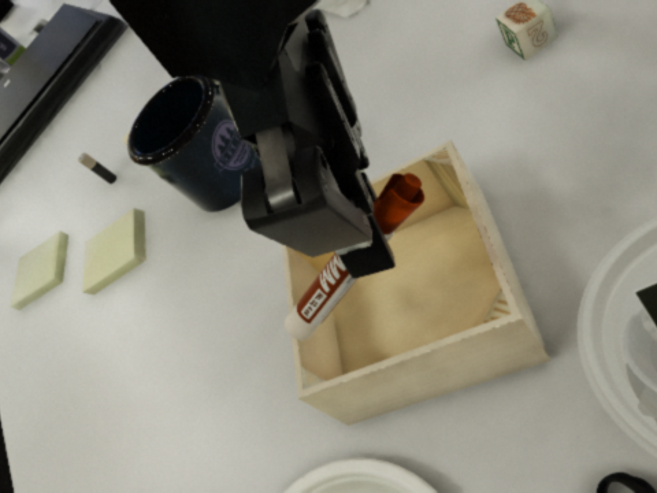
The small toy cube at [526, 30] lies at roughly four hundred twenty-seven millimetres from the camera.
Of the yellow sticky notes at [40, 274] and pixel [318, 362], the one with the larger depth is the yellow sticky notes at [40, 274].
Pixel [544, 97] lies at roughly four hundred twenty millimetres from the camera.
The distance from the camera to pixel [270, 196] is one hundred seventy-one millimetres.
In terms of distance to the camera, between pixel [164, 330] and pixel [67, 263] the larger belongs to pixel [67, 263].
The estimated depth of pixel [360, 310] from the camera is four hundred five millimetres.
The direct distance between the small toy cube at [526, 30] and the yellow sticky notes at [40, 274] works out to five hundred seventy-seven millimetres.
